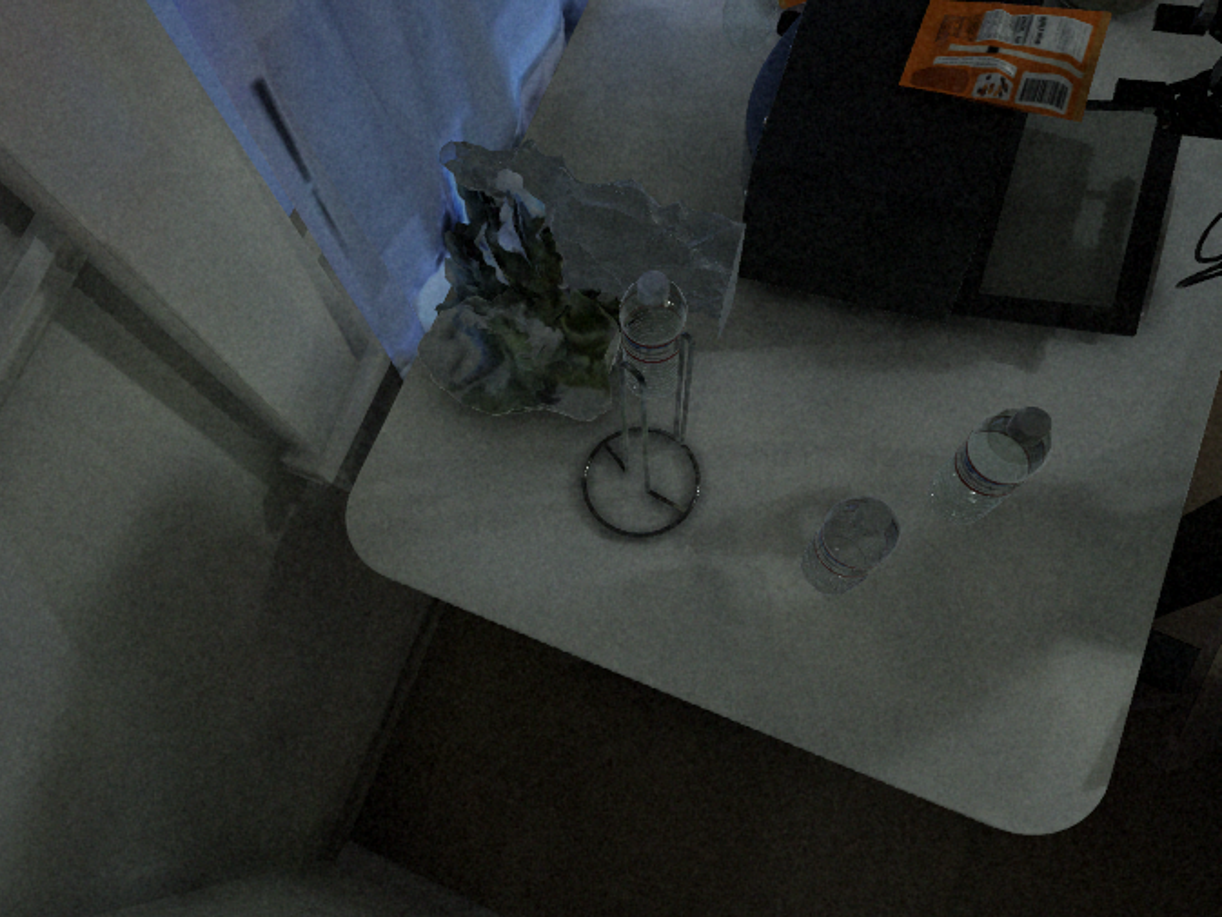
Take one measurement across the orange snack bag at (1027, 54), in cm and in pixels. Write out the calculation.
Physical size ≈ 15.2 cm
Opposite edges: (918, 32), (1096, 68)
Apparent size = √((1096 − 918)² + (68 − 32)²) = 182 px
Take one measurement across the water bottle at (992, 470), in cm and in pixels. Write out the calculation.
Physical size ≈ 6.2 cm
Opposite edges: (962, 441), (1013, 491)
Apparent size = √((1013 − 962)² + (491 − 441)²) = 71 px
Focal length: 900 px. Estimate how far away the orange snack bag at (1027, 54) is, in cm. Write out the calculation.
Distance from the camera = focal length × physical size / apparent size = 900 × 15.2 / 182 = 75.2 cm
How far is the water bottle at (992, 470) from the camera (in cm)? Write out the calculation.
Distance from the camera = focal length × physical size / apparent size = 900 × 6.2 / 71 = 78.6 cm
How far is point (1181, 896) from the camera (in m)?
1.424
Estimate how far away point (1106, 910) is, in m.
1.433
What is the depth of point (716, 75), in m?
1.083
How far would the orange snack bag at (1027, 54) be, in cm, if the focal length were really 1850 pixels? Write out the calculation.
Distance from the camera = focal length × physical size / apparent size = 1850 × 15.2 / 182 = 154.5 cm
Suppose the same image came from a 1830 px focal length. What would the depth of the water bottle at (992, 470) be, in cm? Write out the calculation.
Distance from the camera = focal length × physical size / apparent size = 1830 × 6.2 / 71 = 159.8 cm
